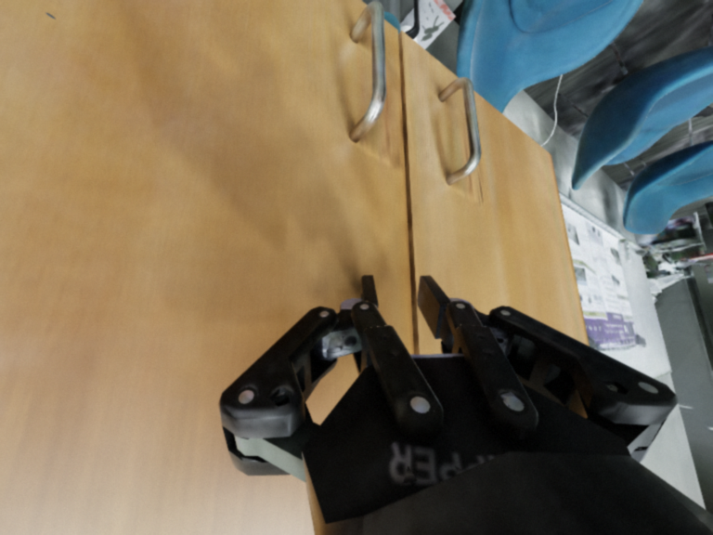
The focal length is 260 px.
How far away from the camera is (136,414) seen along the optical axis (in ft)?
0.340

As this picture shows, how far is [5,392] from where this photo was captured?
0.286 ft

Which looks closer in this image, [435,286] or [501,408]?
[501,408]

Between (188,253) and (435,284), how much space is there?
12.8 cm

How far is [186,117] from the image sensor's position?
135 mm

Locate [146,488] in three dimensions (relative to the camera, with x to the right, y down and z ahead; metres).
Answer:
(-0.080, 0.084, 0.101)

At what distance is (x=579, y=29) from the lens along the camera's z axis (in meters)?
1.116

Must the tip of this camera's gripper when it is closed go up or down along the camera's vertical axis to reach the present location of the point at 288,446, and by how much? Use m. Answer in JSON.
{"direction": "down", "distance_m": 0.034}

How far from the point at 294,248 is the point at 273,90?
0.103 metres

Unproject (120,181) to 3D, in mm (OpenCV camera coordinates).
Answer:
(-103, -37, 115)

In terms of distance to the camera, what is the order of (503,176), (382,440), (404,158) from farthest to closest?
(503,176) → (404,158) → (382,440)

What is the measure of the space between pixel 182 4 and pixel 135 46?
43mm

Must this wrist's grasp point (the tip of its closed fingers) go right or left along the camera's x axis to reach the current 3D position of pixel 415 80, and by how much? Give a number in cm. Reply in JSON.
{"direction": "right", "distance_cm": 3.3}

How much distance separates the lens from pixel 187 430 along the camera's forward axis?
111 millimetres

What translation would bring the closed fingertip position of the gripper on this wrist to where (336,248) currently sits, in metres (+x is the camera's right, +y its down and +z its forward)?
(-0.037, -0.026, 0.000)

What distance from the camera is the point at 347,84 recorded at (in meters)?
0.206

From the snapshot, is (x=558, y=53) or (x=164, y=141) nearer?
(x=164, y=141)

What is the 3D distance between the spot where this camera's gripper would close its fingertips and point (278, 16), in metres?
0.201

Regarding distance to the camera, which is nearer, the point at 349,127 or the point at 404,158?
the point at 349,127

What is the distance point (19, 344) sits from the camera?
0.298 ft

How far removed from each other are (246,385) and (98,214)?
9.8cm

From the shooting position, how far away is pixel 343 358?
0.519 ft

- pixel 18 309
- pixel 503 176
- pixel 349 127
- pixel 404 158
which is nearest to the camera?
pixel 18 309

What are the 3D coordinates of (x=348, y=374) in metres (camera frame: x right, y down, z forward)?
(-0.005, 0.064, 0.158)

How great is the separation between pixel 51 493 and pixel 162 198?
4.47 inches

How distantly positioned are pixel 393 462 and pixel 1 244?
147 millimetres

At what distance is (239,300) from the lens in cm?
13.2
